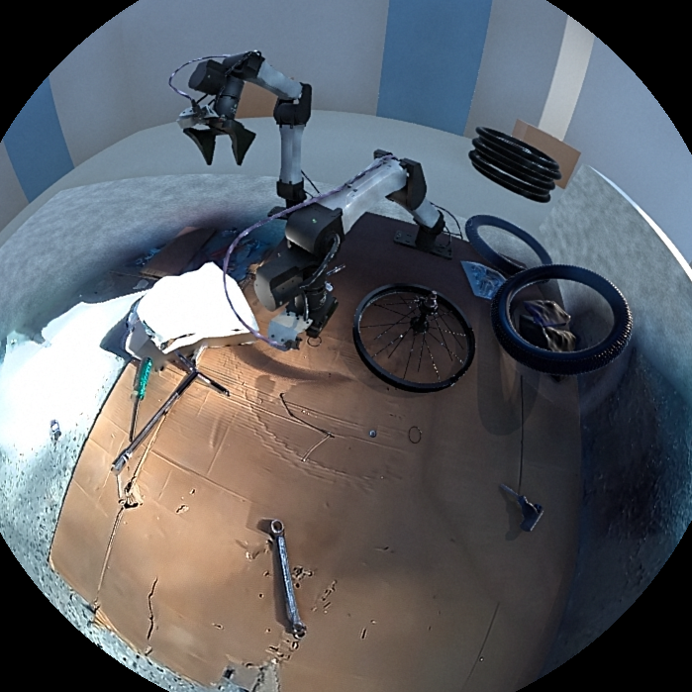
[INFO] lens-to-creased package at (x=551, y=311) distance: 0.69 meters
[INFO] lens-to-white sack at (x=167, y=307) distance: 0.51 meters
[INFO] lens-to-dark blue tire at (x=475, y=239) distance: 0.83 meters
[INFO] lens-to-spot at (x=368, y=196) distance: 0.40 meters
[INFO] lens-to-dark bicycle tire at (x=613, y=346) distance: 0.39 meters
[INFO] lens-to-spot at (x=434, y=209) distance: 0.63 meters
